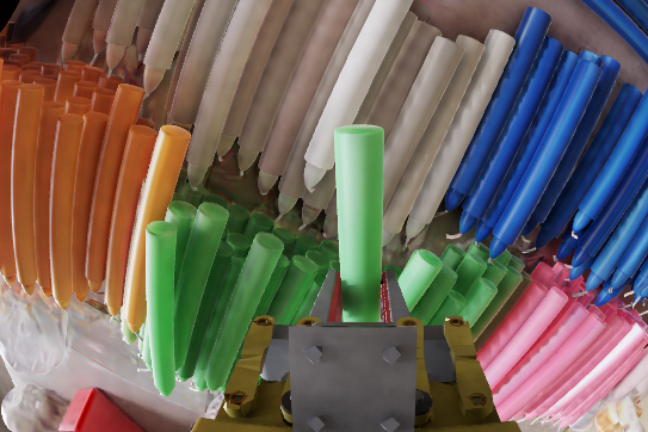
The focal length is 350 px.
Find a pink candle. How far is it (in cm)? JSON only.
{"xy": [588, 356], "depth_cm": 36.4}
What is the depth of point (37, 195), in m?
0.196
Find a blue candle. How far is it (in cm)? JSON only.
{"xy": [511, 86], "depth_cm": 24.4}
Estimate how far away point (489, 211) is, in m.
0.304
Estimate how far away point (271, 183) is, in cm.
27.8
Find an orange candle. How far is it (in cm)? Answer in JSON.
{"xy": [104, 201], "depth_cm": 22.5}
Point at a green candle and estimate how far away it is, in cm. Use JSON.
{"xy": [355, 167], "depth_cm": 15.0}
